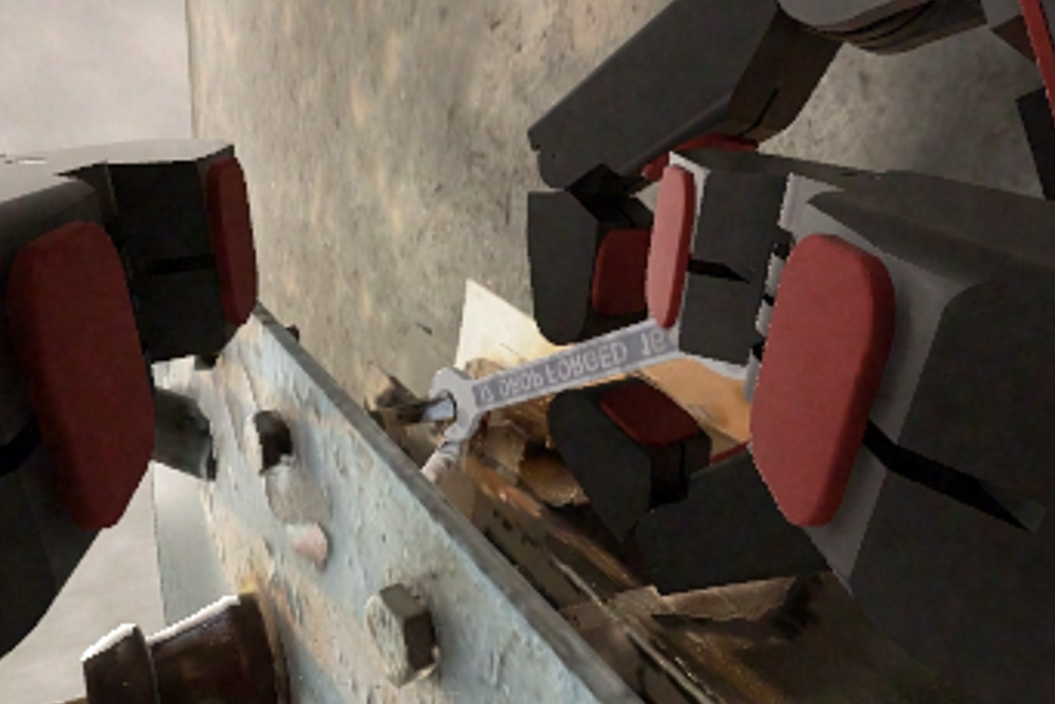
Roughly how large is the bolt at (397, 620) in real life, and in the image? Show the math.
Actual span ~ 1.7 cm
Opposite edges: (386, 587), (417, 678)
Span in the image = sqrt((417 - 386)**2 + (678 - 587)**2) = 96 px
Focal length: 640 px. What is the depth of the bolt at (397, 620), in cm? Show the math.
Distance = focal length * actual span / span in the image = 640 * 1.7 / 96 = 11.3 cm
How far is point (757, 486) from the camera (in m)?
0.184
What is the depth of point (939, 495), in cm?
6.2
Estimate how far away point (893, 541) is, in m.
0.067
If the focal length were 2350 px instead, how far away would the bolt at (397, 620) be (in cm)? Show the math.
Distance = focal length * actual span / span in the image = 2350 * 1.7 / 96 = 41.6 cm
